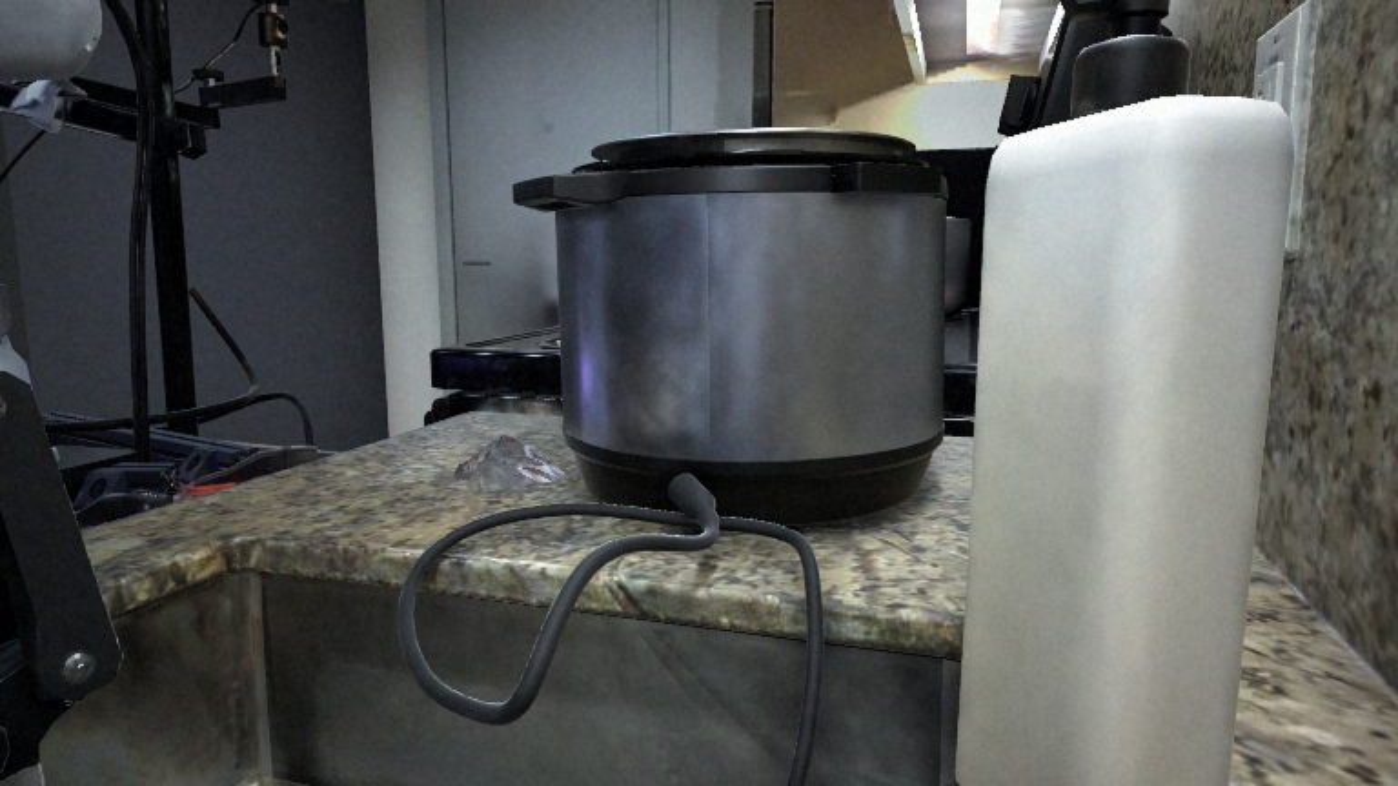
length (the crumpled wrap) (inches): 2.4
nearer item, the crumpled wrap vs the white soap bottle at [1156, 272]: white soap bottle
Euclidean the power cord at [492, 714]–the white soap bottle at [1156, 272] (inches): 9.0
